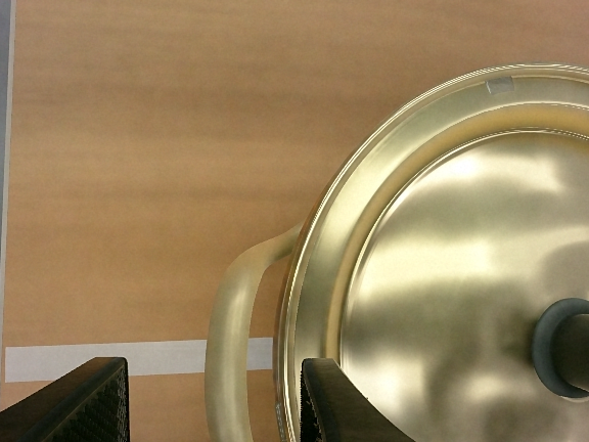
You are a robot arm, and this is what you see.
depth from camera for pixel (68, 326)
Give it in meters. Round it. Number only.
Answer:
0.21
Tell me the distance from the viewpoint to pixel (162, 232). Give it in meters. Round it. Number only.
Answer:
0.22
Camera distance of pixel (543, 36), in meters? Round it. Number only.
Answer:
0.27
